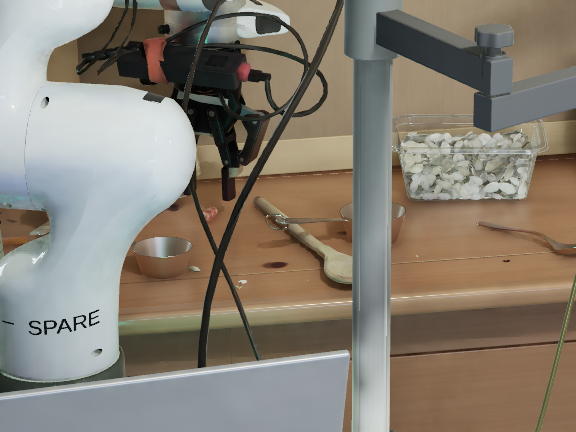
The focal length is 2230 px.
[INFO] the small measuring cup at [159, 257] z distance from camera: 2.3 m
